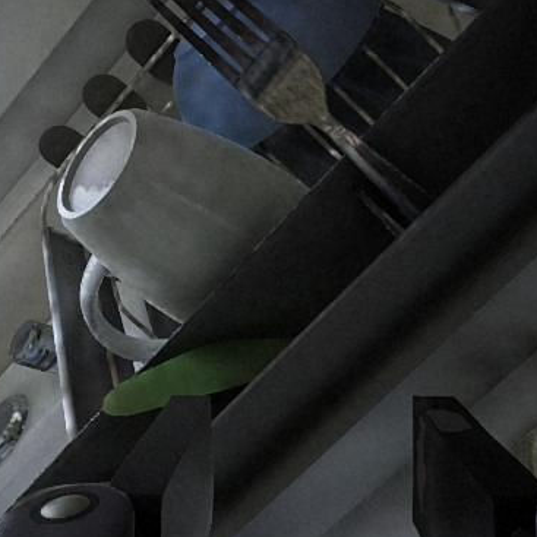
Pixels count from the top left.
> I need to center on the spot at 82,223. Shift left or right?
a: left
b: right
a
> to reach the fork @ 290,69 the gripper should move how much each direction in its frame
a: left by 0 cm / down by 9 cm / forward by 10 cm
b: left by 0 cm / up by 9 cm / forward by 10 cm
b
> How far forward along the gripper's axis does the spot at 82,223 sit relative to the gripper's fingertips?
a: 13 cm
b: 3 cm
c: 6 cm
a
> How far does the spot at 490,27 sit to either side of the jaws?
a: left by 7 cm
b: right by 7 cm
b
